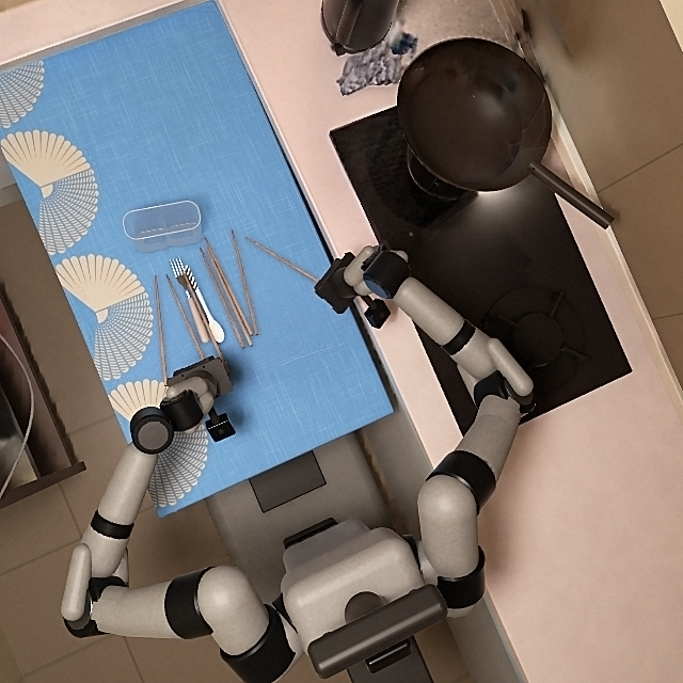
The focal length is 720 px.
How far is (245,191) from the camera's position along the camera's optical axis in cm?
154.9

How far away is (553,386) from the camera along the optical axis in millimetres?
1550

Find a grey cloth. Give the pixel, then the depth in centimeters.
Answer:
(368, 65), 153.6 centimeters

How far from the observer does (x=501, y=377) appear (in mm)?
1182

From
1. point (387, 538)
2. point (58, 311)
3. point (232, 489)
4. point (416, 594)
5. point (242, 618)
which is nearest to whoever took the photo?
point (416, 594)

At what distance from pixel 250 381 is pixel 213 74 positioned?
2.197 ft

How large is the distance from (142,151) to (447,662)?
70.30 inches

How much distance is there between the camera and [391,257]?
46.13 inches

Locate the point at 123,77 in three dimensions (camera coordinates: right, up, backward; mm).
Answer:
(-463, 561, -1530)

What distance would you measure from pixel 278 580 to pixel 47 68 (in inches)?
55.97

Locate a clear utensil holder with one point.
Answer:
[180,232]

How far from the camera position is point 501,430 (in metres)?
1.112

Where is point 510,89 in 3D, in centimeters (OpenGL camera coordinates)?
(34.6, 51.6, -147.5)

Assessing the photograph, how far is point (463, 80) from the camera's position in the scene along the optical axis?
1487 mm

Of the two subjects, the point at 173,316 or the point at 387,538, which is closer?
the point at 387,538

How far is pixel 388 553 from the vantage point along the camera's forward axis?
1025mm

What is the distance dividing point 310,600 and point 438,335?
0.464m

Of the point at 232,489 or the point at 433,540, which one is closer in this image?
the point at 433,540

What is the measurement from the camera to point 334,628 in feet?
3.285

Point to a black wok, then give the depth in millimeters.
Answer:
(429, 99), 1489 millimeters

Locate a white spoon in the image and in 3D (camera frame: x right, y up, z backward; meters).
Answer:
[212, 322], at (-0.269, 0.039, -1.506)
